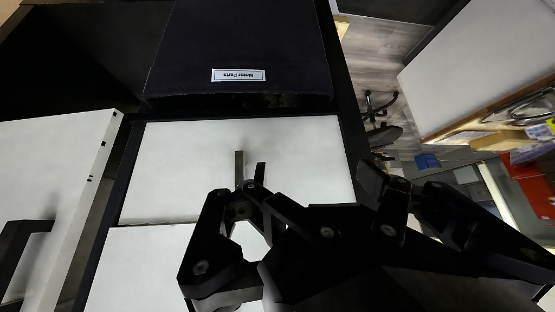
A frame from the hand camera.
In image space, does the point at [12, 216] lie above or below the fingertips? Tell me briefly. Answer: In the photo, the point at [12, 216] is below the fingertips.
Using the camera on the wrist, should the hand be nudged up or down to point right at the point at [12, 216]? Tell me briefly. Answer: Down from the camera's view.
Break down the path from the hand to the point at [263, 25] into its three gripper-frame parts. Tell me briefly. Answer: Approximately 5.4 cm left, 18.2 cm up and 26.5 cm forward.
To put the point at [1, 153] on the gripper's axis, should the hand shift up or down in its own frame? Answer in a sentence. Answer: To aim directly at the point at [1, 153], the end effector must shift, in its own frame, down.
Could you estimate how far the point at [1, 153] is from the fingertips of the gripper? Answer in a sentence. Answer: It measures 44.4 cm.
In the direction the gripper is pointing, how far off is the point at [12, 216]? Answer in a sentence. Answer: I'd say 1.7 cm.
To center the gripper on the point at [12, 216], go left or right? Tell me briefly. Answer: Going by the photo, left.
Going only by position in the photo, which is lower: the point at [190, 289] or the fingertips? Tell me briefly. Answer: The point at [190, 289] is lower in the photo.
